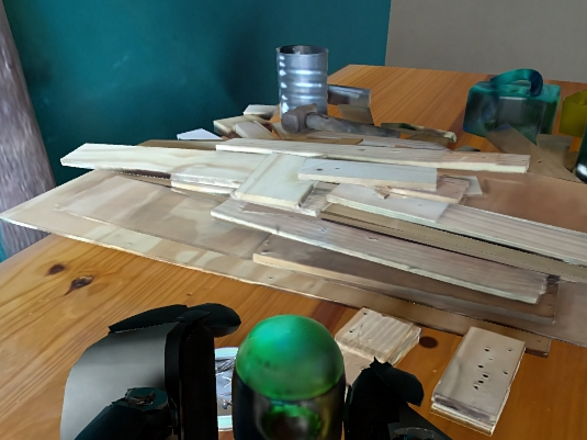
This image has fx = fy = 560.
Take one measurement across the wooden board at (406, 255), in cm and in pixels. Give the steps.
True span ~ 40.4 cm
Endpoints: (215, 207), (540, 290)
Span in the image = sqrt((540 - 215)**2 + (290 - 207)**2) = 335 px
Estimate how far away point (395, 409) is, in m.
0.120
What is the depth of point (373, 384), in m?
0.133
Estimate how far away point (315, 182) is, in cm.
73.4
